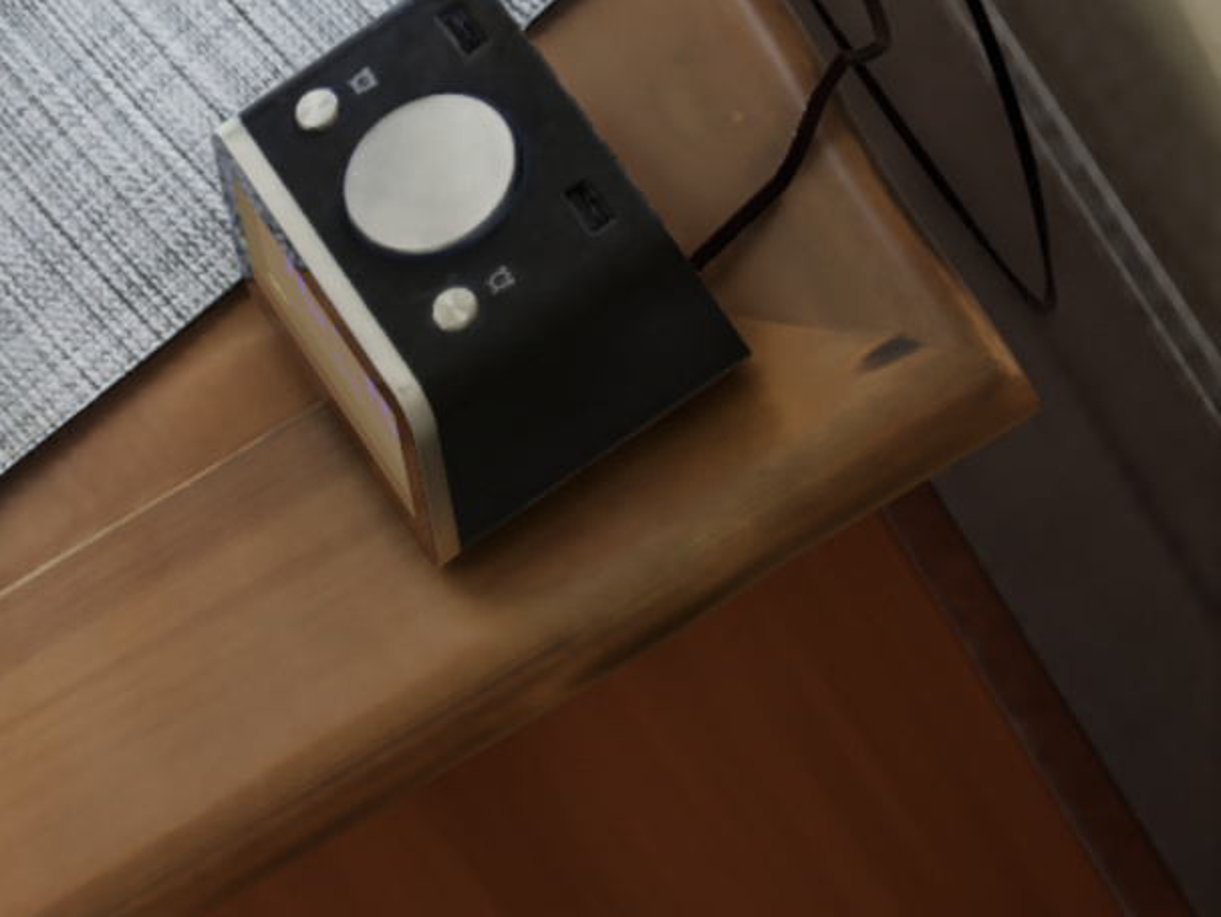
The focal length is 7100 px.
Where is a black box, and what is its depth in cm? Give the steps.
Pixel: (492, 331)
Opposite edges: (320, 56), (593, 461)
Size in pixels = sqrt((593 - 320)^2 + (461 - 56)^2) = 488 px
Actual size ≈ 10.8 cm
Distance = focal length * actual size / size in pixels = 7100 * 10.8 / 488 = 157.1 cm
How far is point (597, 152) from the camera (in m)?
1.54
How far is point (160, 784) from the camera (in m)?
1.57
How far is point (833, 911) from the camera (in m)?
1.77
